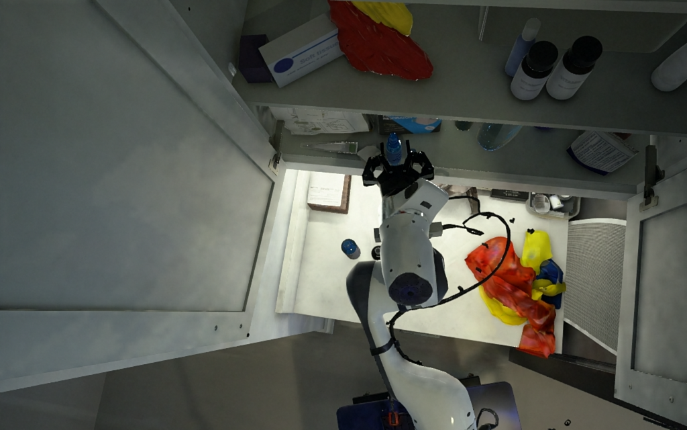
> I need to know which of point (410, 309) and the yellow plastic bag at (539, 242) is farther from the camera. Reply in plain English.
The more distant is the yellow plastic bag at (539, 242).
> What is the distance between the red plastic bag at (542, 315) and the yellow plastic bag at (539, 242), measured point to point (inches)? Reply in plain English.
Roughly 8.6 in in a straight line.
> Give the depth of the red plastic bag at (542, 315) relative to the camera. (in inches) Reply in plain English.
53.8 in from the camera.
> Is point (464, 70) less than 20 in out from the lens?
no
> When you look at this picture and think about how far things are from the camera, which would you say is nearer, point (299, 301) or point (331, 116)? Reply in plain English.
The nearer one is point (331, 116).
